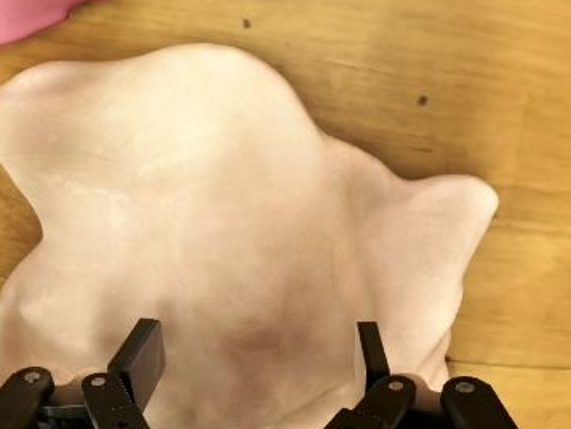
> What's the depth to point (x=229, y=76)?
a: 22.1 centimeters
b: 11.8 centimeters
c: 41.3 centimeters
a
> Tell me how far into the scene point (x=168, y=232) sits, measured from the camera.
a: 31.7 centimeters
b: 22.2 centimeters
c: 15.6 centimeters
b
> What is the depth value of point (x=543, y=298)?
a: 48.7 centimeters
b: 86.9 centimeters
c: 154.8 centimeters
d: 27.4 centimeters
d
